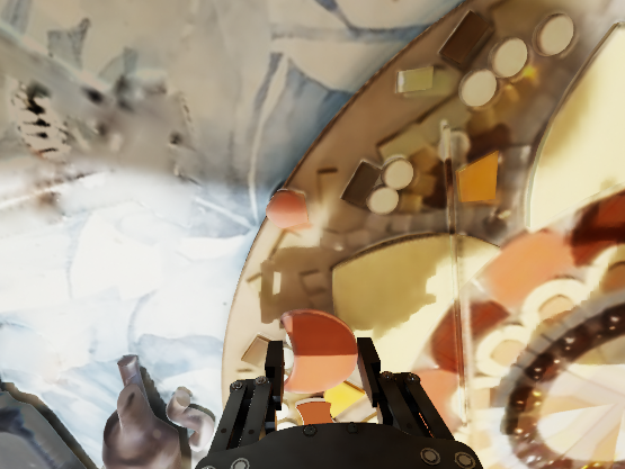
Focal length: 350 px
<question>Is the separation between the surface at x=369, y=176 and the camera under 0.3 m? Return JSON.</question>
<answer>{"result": true}</answer>
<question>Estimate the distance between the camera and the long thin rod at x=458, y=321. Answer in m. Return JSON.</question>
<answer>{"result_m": 0.194}</answer>
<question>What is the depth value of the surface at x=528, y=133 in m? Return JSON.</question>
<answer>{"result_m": 0.169}</answer>
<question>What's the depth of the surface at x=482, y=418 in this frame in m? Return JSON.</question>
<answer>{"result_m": 0.229}</answer>
